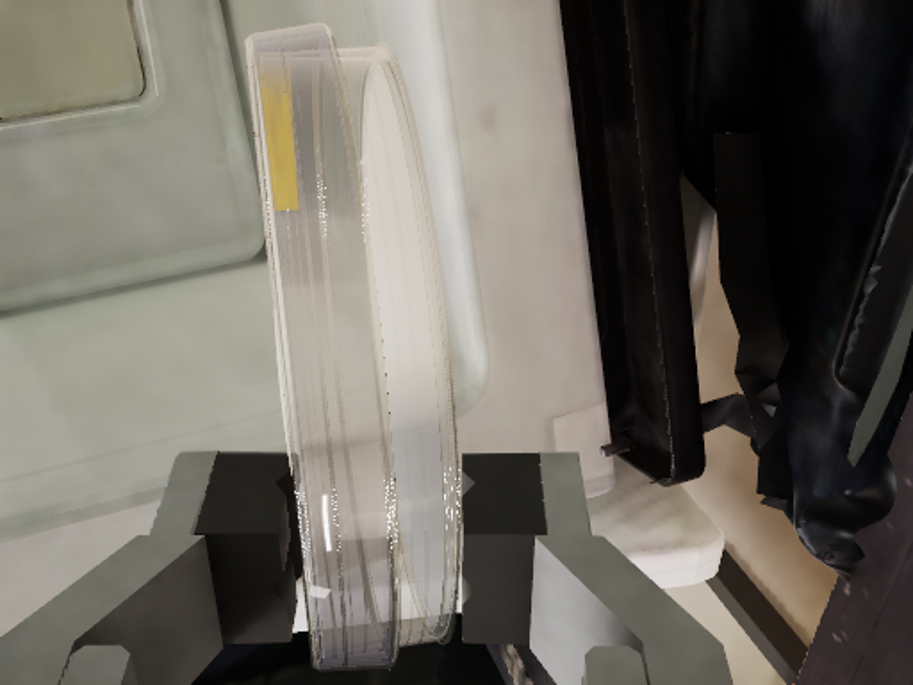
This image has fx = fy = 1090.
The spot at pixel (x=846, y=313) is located 156 mm from the end effector's fingertips.
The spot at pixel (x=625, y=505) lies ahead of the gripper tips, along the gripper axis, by 148 mm.
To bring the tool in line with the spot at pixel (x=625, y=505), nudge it right.
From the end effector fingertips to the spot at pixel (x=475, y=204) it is 127 mm.
